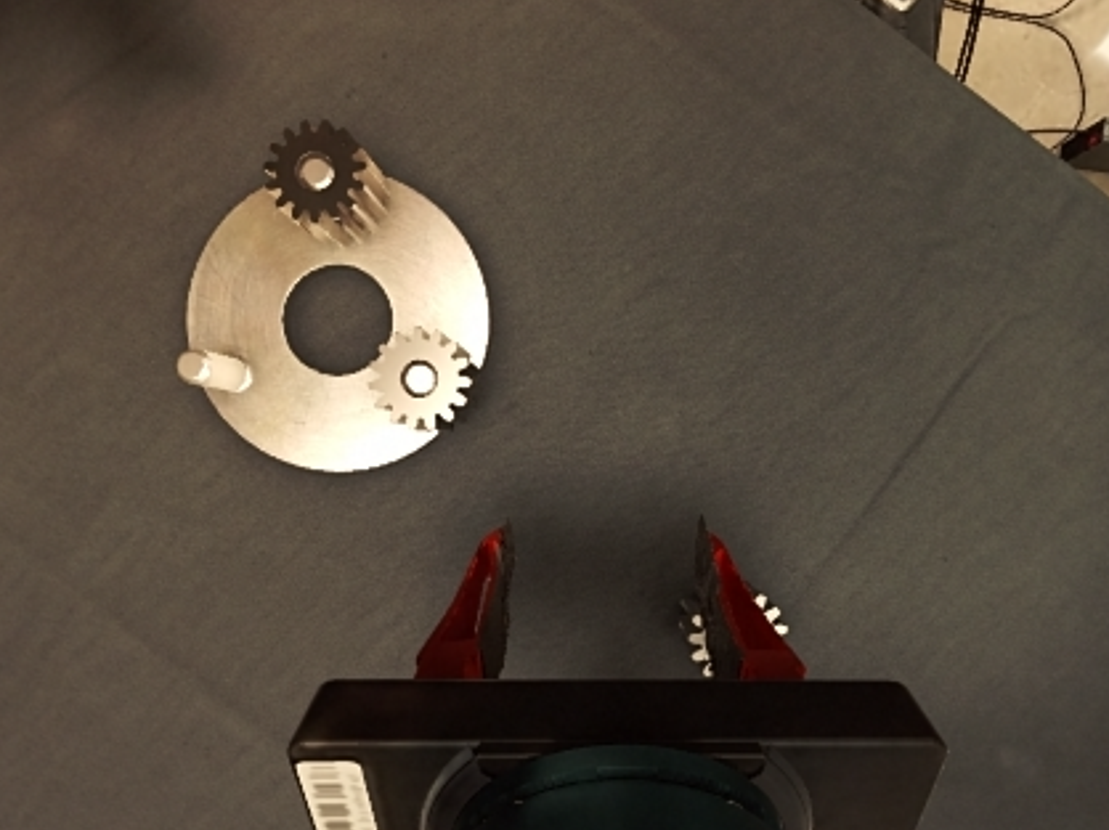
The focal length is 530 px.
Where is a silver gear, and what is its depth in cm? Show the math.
Pixel: (449, 404)
Opposite edges: (390, 347), (463, 421)
Span in the image = sqrt((463 - 390)^2 + (421 - 347)^2) = 104 px
True span: about 4.2 cm
Distance from the camera = focal length * true span / span in the image = 530 * 4.2 / 104 = 21.4 cm
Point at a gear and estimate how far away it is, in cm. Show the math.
Pixel: (325, 213)
Opposite edges: (292, 218), (363, 147)
Span in the image = sqrt((363 - 292)^2 + (218 - 147)^2) = 100 px
True span: about 4.1 cm
Distance from the camera = focal length * true span / span in the image = 530 * 4.1 / 100 = 21.7 cm
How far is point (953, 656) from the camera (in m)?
0.25
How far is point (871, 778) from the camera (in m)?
0.09
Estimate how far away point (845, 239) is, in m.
0.25
